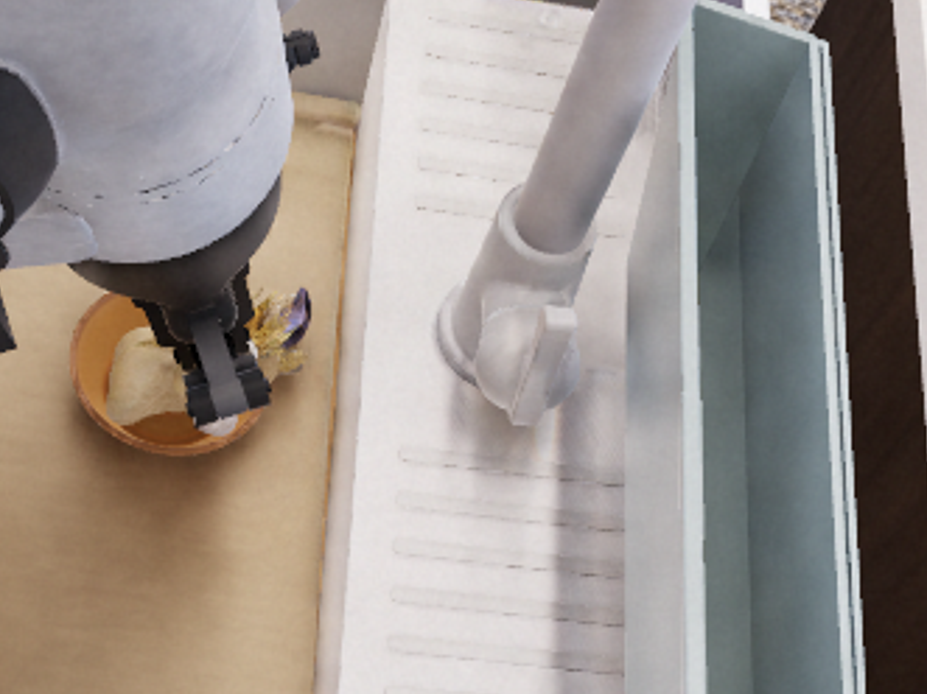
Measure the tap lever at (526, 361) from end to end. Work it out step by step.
Real size ≈ 4.0 cm
Edges: (526, 308), (526, 425)
Size in the image = 425 - 308 = 117 px
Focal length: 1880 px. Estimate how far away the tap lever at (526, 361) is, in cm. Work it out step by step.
Depth = focal length * real size / size in the image = 1880 * 4.0 / 117 = 64.3 cm
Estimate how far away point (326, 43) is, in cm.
80.3
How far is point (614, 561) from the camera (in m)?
0.670
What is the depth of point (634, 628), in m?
0.586
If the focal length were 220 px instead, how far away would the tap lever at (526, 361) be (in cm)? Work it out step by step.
Depth = focal length * real size / size in the image = 220 * 4.0 / 117 = 7.5 cm
